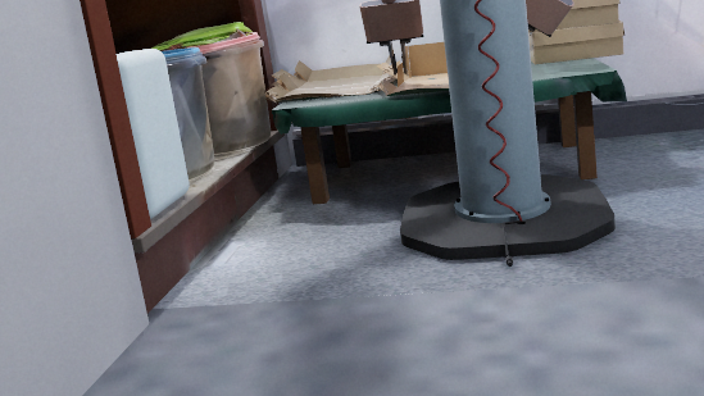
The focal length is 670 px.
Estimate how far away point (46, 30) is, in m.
1.00
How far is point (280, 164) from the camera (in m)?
2.14
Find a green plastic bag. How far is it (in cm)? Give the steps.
Position in the image: (182, 40)
Endpoints: (159, 44), (248, 28)
Size in pixels = √((248 − 159)² + (44 − 28)²) = 90 px
Real size ≈ 24.7 cm
Distance = focal length × real size ÷ size in pixels = 670 × 24.7 ÷ 90 = 183.9 cm
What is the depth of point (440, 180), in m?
1.86
